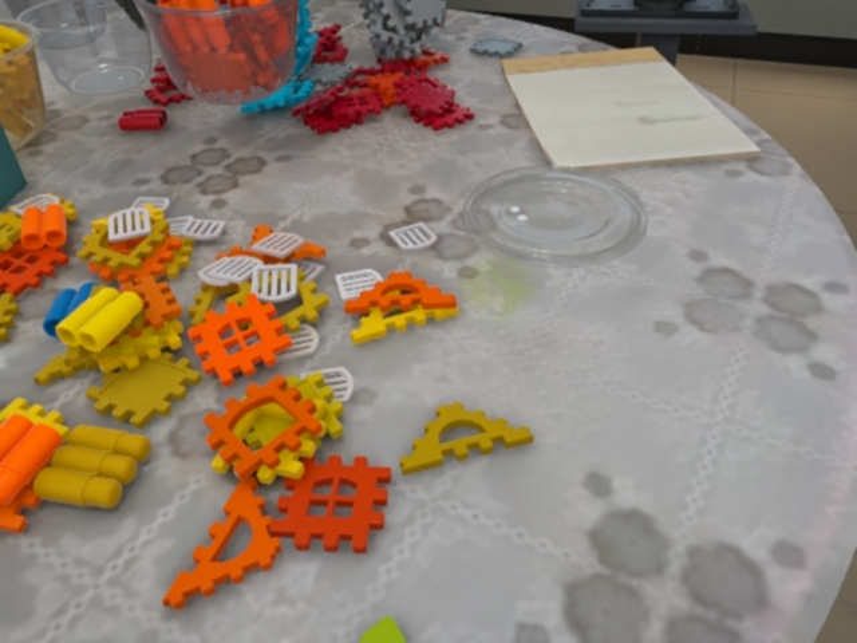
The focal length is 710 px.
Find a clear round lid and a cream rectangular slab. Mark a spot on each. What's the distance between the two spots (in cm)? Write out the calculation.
Clear round lid: at (592, 213), depth ≈ 56.4 cm
Cream rectangular slab: at (635, 117), depth ≈ 69.2 cm
Offset in the image plane ≈ 13.4 cm
Depth offset = 69.2 − 56.4 = 12.8 cm
Total distance = √(offset in the image plane² + depth offset²) = √(13.4² + 12.8²) = 18.5 cm
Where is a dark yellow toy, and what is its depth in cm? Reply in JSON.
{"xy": [86, 480], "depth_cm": 35.7}
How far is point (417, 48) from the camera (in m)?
0.796
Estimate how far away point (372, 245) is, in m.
0.544
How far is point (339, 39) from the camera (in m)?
0.900
